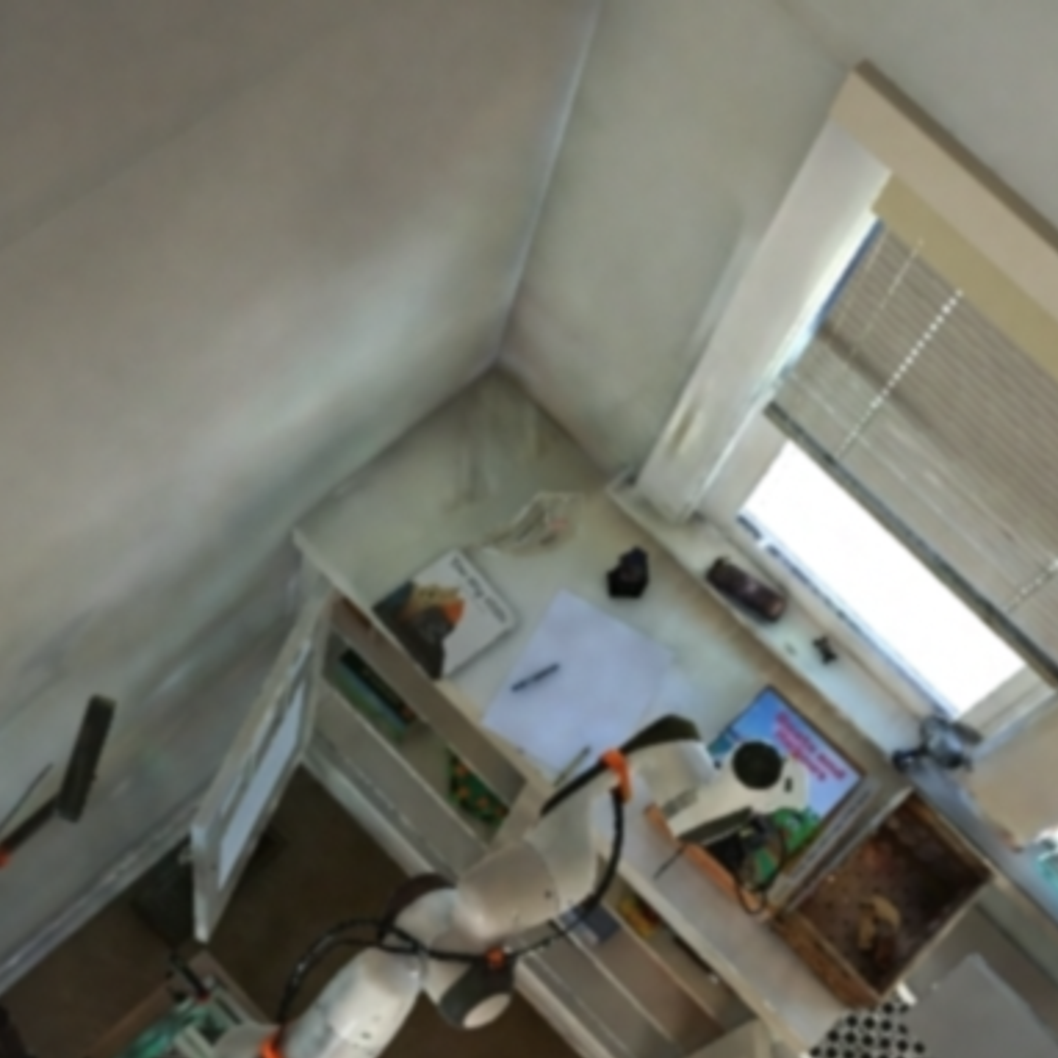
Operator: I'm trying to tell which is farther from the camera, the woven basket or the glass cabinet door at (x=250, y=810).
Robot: the glass cabinet door
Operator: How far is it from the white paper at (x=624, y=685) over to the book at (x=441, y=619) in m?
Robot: 0.32 metres
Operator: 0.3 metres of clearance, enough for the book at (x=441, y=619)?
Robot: yes
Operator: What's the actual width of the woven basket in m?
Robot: 0.20 metres
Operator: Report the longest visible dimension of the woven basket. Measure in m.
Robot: 0.31 metres
